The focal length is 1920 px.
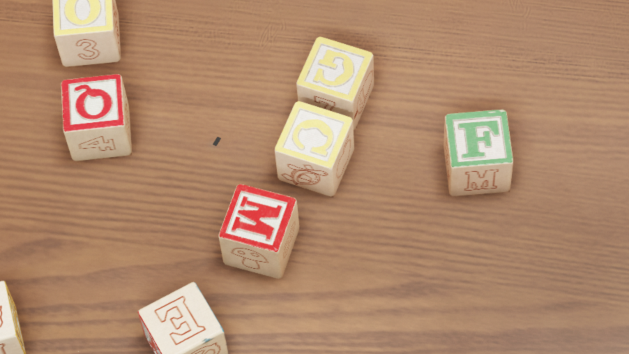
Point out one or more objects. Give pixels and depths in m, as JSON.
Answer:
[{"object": "block", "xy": [178, 336], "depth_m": 0.875}]

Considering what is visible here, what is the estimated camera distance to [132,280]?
3.030 ft

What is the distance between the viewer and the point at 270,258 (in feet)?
2.960

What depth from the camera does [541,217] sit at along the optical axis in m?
0.931

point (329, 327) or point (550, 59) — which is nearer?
point (329, 327)

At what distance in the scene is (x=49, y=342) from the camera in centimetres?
91.0

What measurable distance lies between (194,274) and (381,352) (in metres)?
0.098

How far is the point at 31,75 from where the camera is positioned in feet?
3.216

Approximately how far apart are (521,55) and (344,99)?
0.338 feet

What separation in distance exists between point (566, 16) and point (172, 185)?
221 millimetres

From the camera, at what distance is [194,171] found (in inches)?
37.41

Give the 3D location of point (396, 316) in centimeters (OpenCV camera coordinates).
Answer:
(3.9, 6.6, 90.9)

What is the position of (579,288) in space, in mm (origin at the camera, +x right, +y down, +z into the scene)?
(126, 53, 912)

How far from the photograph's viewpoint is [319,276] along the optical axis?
920 millimetres

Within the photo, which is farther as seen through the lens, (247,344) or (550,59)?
(550,59)

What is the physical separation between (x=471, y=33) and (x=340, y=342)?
18.3 centimetres

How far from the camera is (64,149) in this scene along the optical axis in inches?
37.76
